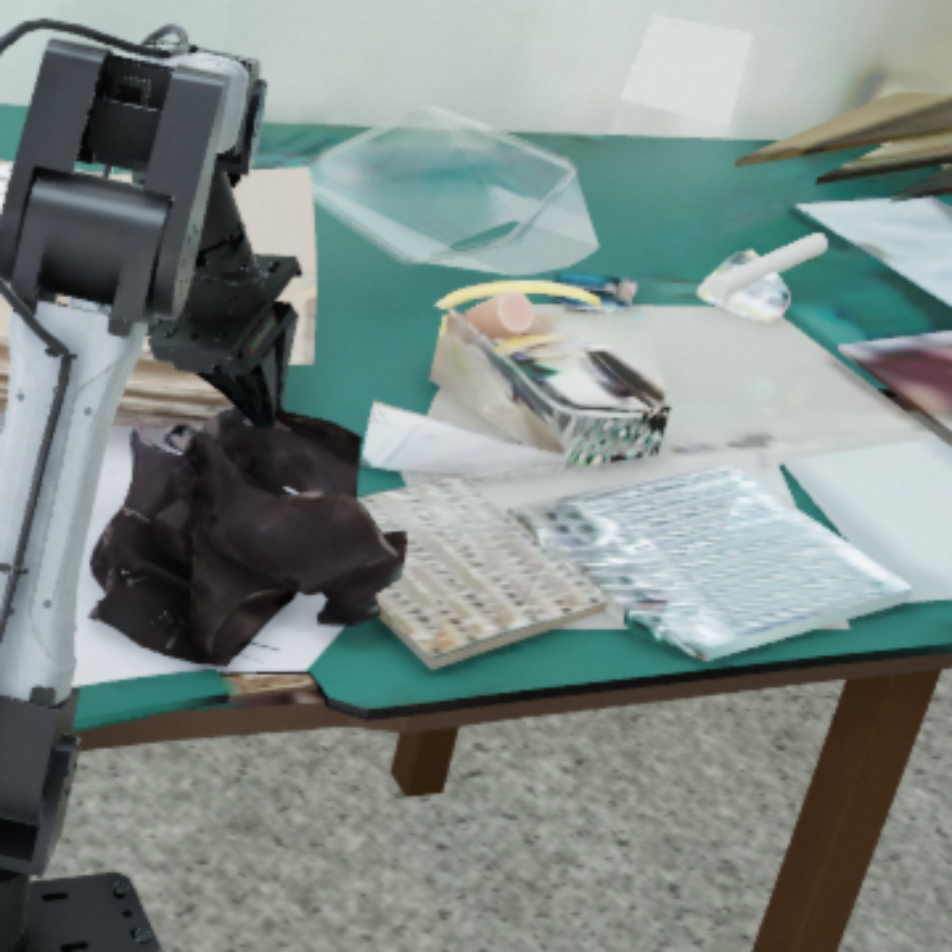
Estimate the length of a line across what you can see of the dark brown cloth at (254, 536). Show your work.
Real span: about 21.8 cm
Endpoints: (101, 536), (407, 536)
Span in the image = 407 - 101 = 306 px
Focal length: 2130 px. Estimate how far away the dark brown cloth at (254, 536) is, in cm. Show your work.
Depth = focal length * real span / span in the image = 2130 * 21.8 / 306 = 151.7 cm
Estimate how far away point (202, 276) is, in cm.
130.3
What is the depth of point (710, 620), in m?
1.528
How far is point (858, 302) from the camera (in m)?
2.189
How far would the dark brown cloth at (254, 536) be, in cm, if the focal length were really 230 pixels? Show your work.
Depth = focal length * real span / span in the image = 230 * 21.8 / 306 = 16.4 cm
